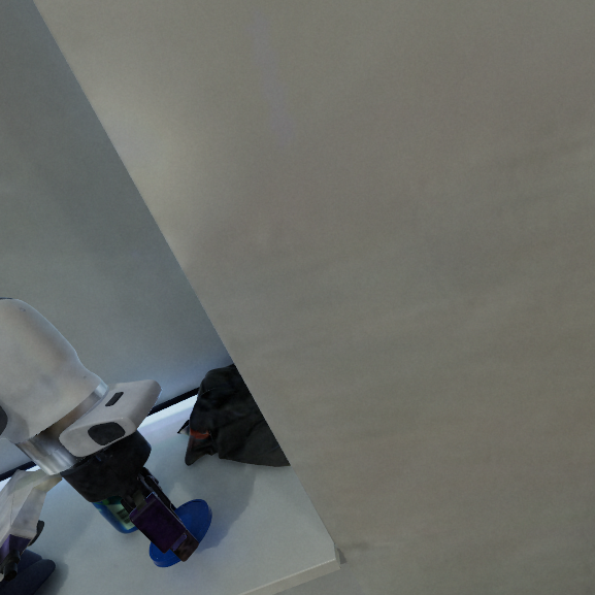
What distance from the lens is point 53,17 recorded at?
0.219m

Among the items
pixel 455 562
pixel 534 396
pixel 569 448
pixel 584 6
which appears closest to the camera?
pixel 584 6

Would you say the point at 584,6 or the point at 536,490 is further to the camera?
the point at 536,490

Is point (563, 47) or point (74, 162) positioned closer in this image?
point (563, 47)

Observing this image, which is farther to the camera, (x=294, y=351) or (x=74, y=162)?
(x=74, y=162)

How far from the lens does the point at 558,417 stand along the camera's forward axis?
32.5cm

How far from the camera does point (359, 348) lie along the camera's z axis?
295 millimetres

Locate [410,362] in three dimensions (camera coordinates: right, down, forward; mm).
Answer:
(109, 61, 301)

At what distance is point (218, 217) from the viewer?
25.8 centimetres

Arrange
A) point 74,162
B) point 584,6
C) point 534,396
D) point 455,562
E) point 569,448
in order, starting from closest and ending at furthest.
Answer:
point 584,6, point 534,396, point 569,448, point 455,562, point 74,162

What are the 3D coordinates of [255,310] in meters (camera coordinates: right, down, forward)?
(-0.035, 0.011, 0.282)

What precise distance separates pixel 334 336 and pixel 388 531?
0.829 ft

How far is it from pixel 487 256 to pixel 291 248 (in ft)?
0.558

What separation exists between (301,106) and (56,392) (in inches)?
13.34

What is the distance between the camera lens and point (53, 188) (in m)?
0.633

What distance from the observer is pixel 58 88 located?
0.599 metres

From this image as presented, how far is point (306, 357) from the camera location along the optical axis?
0.974 ft

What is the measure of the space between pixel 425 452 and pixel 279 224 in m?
0.276

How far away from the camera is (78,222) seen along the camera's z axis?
2.136 ft

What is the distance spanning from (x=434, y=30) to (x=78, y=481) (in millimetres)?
506

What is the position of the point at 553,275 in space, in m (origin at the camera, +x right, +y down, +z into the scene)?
(0.232, -0.020, 0.278)

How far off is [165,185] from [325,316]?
6.45 inches

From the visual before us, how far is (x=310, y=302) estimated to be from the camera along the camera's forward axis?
281 millimetres
